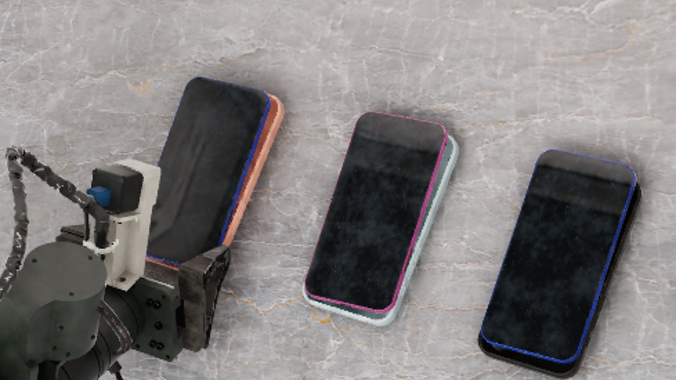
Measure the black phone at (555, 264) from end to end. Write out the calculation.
Physical size: about 14.7 cm
Endpoints: (526, 353), (591, 157)
Size in the image = sqrt((591 - 526)^2 + (353 - 157)^2) = 206 px
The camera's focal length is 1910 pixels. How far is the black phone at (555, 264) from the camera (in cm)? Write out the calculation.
Distance = focal length * physical size / size in the image = 1910 * 14.7 / 206 = 136.3 cm
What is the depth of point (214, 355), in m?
1.441
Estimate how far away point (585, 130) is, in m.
1.372
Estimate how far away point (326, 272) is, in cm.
140.2
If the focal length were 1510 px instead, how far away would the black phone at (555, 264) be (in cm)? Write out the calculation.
Distance = focal length * physical size / size in the image = 1510 * 14.7 / 206 = 107.8 cm
